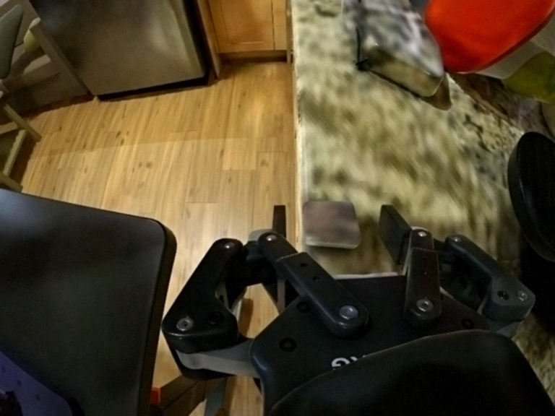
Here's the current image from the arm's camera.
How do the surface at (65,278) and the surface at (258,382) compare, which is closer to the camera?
the surface at (258,382)
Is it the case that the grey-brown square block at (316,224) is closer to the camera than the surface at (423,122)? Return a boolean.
true
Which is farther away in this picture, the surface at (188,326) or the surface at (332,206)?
the surface at (332,206)
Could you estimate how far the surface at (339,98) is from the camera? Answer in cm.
approx. 22.8 cm
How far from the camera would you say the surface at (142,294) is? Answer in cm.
approx. 15.0 cm
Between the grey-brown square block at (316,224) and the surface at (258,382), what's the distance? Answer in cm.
approx. 11.1 cm
